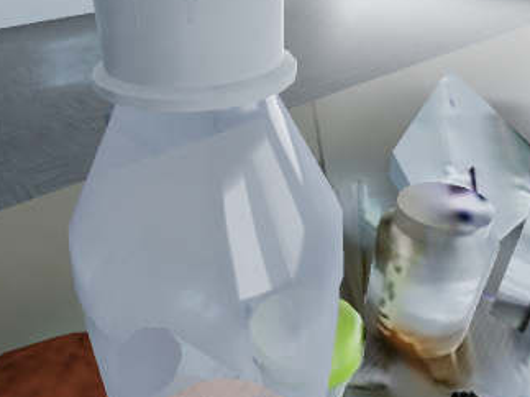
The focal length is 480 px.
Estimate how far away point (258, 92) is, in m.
0.078
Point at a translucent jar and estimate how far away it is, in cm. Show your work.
Position in the image: (414, 291)
Opposite edges: (400, 352), (455, 185)
Apparent size = sqrt((455 - 400)**2 + (352 - 185)**2) = 176 px
True size ~ 16.6 cm
Depth = focal length * true size / apparent size = 480 * 16.6 / 176 = 45.3 cm
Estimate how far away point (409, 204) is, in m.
0.424
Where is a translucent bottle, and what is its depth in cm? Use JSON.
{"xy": [250, 296], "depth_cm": 8.6}
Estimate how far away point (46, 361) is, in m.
0.184
